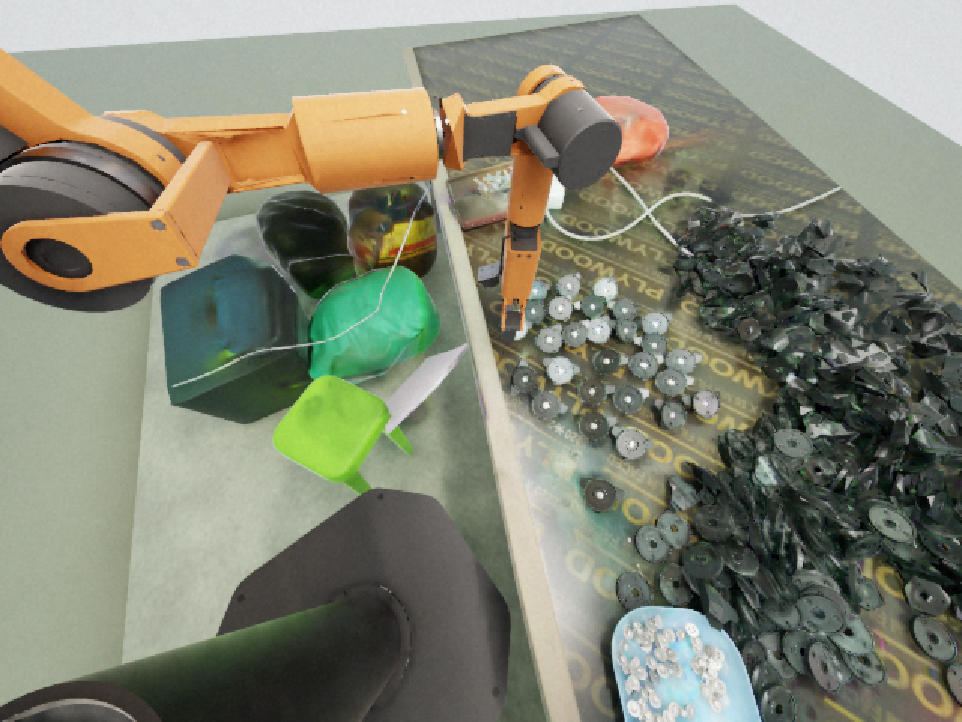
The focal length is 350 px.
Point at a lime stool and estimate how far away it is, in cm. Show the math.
Position in the image: (340, 433)
Endpoints: (322, 478), (370, 392)
Size in the image = sqrt((370 - 322)^2 + (478 - 392)^2) = 98 px
Physical size: about 22.3 cm
Depth = focal length * physical size / size in the image = 350 * 22.3 / 98 = 79.6 cm
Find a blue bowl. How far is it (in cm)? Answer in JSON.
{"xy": [684, 692], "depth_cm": 38.1}
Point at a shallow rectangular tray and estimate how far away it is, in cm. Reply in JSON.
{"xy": [465, 209], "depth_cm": 78.3}
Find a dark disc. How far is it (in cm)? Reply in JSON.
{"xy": [859, 649], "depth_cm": 39.1}
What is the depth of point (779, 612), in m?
0.41
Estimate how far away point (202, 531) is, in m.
1.10
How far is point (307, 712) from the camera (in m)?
0.28
